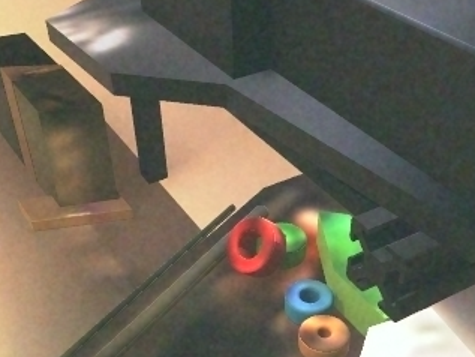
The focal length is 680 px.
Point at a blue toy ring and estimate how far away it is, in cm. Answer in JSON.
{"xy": [313, 302], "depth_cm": 39.9}
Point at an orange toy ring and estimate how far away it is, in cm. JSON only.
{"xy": [327, 347], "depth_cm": 35.9}
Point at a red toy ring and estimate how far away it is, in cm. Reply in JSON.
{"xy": [236, 251], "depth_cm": 41.7}
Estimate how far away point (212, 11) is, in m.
0.205
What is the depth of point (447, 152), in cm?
15.5
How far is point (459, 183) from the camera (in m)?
0.155
